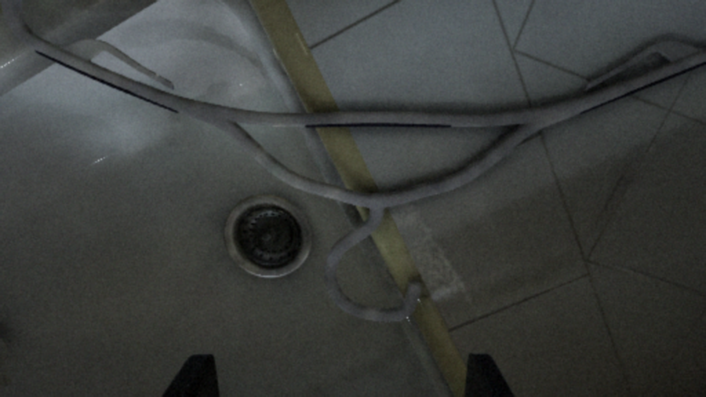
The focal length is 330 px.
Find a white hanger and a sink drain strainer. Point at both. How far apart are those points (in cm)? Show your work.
White hanger: pixel (688, 59), depth ≈ 18.9 cm
Sink drain strainer: pixel (265, 230), depth ≈ 43.5 cm
Offset across the image ≈ 33.6 cm
Depth offset = 43.5 − 18.9 = 24.6 cm
Straight-line distance = √(offset across the image² + depth offset²) = √(33.6² + 24.6²) = 41.6 cm
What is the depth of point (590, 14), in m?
0.189
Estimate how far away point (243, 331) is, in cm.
44.8
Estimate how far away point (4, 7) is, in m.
0.182
